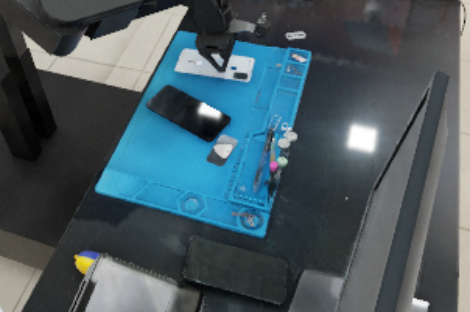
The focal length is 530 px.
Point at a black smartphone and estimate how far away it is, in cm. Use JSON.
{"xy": [248, 278], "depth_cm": 80.3}
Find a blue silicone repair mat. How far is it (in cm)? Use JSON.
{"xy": [167, 149], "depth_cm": 99.1}
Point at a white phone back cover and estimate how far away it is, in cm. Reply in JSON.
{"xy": [248, 62], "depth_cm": 113.4}
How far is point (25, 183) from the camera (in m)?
1.590
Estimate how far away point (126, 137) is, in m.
1.018
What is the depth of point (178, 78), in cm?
112.0
